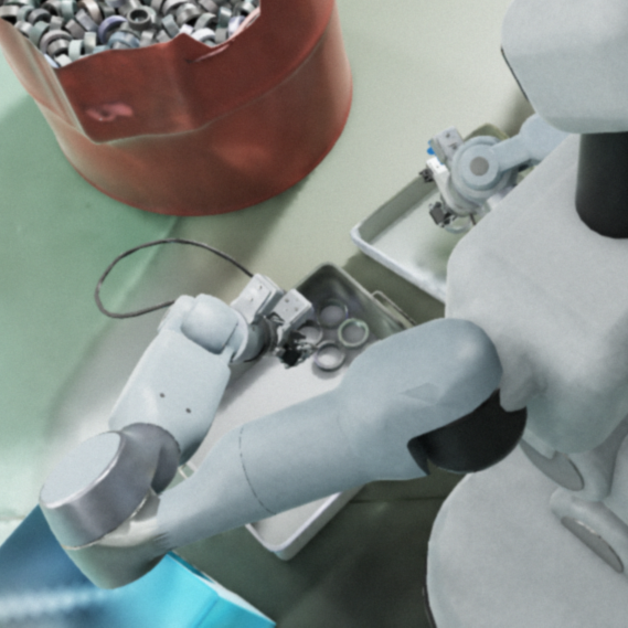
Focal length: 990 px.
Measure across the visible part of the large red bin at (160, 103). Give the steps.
Physical size ~ 58.7 cm
Opposite edges: (11, 68), (350, 68)
Size in the image = 350 - 11 = 339 px
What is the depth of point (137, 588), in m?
1.25
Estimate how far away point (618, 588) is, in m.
1.24
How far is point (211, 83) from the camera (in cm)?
150.9
